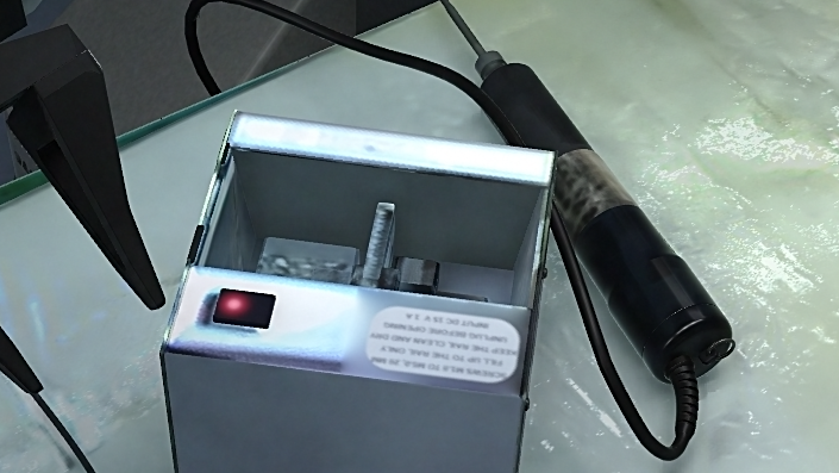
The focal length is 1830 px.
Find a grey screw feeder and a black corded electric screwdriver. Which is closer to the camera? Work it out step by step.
Grey screw feeder: pixel (314, 318), depth ≈ 63.7 cm
Black corded electric screwdriver: pixel (618, 243), depth ≈ 81.8 cm
Compare the depths: 63.7 < 81.8
Closer: grey screw feeder
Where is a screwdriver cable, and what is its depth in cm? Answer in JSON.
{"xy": [683, 371], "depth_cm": 79.1}
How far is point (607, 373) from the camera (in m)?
0.74
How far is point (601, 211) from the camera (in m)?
0.83
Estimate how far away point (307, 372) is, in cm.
62.3
